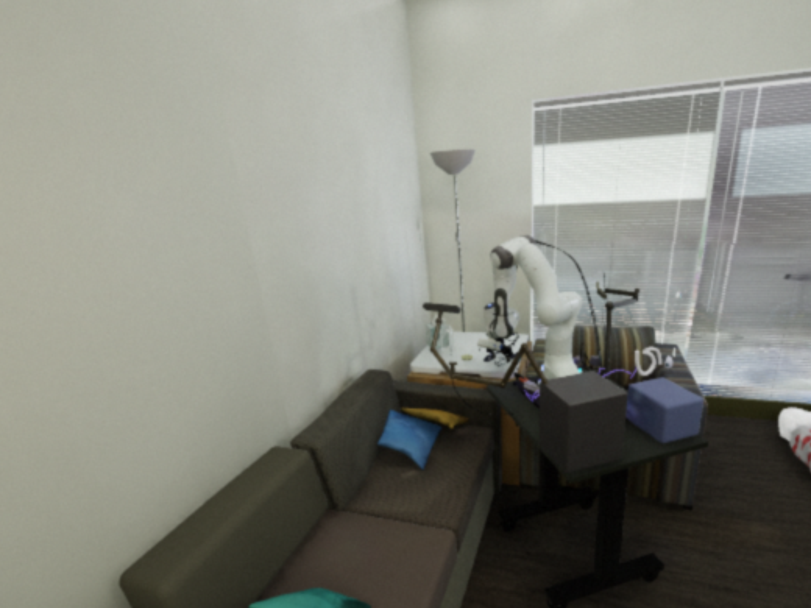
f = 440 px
What is the distance between the camera and the blue box at pixel (x=671, y=413)? Roughly is fine.
The blue box at pixel (x=671, y=413) is at a depth of 151 cm.
Ignore everything else; how wide is the dark grey box at pixel (x=565, y=431)? Roughly is fine.
The dark grey box at pixel (x=565, y=431) is approximately 27 cm in width.
